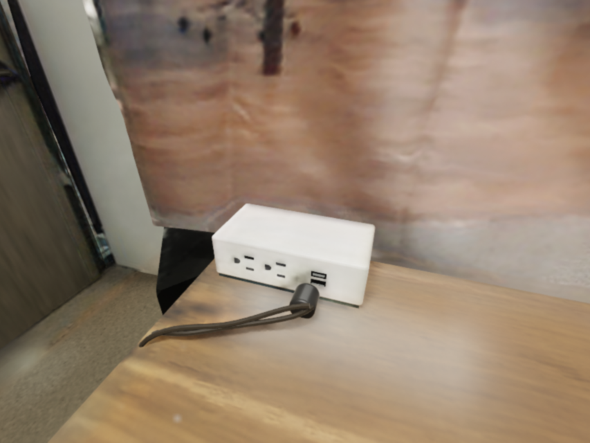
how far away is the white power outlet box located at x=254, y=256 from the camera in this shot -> 10.1 inches
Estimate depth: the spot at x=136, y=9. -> 11.6 inches
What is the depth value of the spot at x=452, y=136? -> 10.6 inches
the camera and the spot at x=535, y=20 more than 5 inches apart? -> yes
